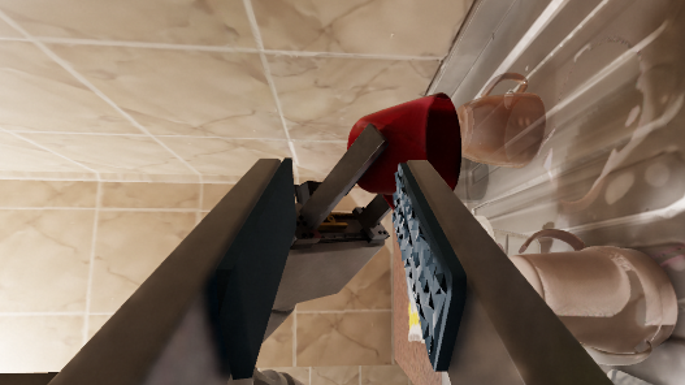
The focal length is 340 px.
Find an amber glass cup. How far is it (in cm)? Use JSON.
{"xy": [519, 113], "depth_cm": 36.7}
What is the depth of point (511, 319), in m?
0.036
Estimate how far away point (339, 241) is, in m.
0.306
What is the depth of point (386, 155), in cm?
23.7
